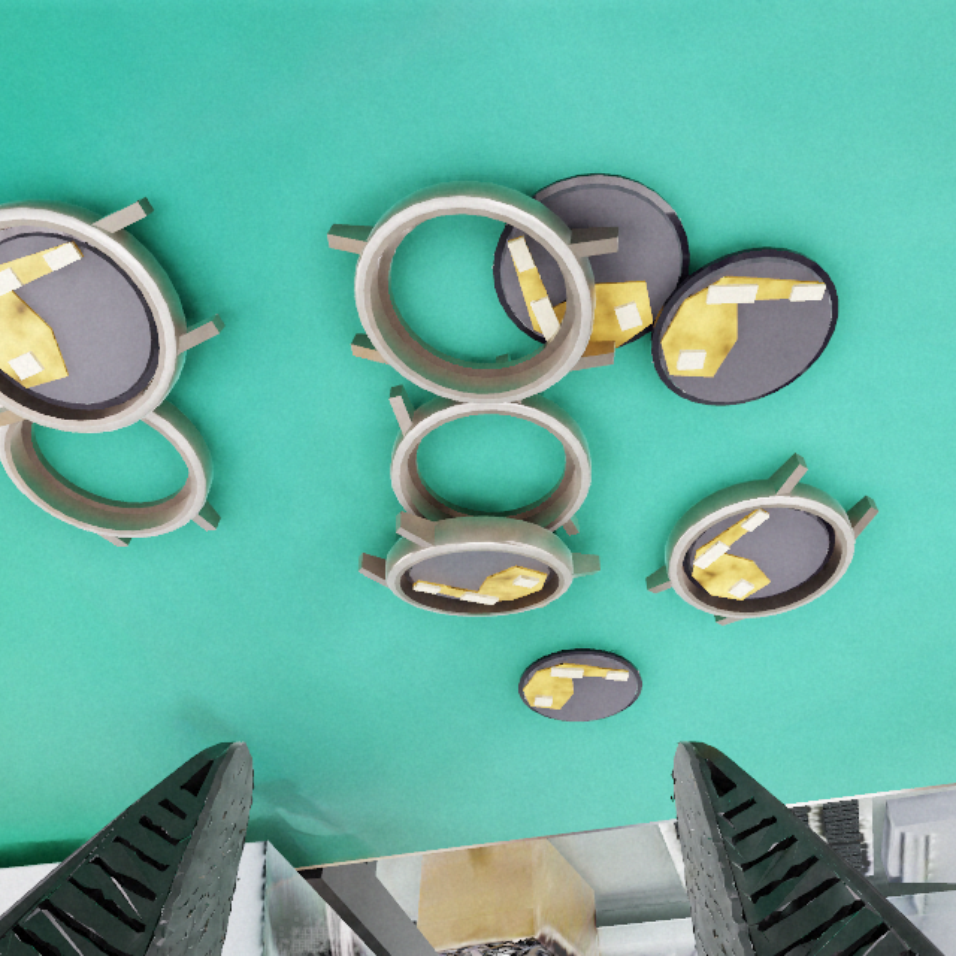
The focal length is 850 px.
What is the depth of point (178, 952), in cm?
9.3
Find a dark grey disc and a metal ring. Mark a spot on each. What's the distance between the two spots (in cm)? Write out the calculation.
Dark grey disc: at (598, 696), depth ≈ 25.3 cm
Metal ring: at (36, 474), depth ≈ 19.4 cm
Gap in the image plane ≈ 15.0 cm
Depth gap = 25.3 − 19.4 = 5.9 cm
Total distance = √(gap in the image plane² + depth gap²) = √(15.0² + 5.9²) = 16.1 cm
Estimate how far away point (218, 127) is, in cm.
14.4
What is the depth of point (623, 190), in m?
0.148
